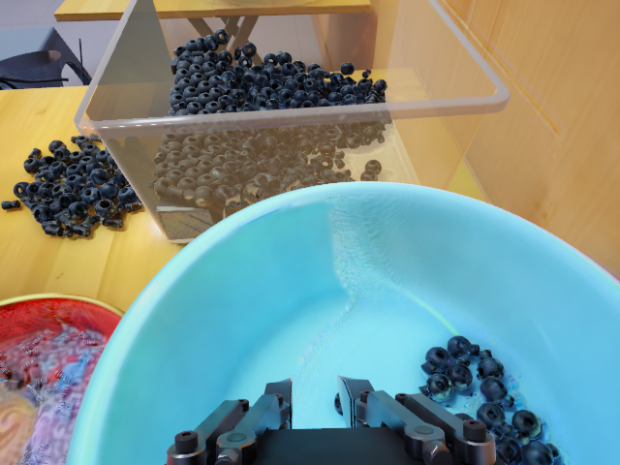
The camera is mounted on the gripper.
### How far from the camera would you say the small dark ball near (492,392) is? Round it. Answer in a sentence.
The camera is separated from the small dark ball near (492,392) by 27 cm.

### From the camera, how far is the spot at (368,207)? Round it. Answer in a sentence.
Measured from the camera, the spot at (368,207) is 30 cm away.

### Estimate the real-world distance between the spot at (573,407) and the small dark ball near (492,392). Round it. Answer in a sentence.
The distance from the spot at (573,407) to the small dark ball near (492,392) is 5 cm.

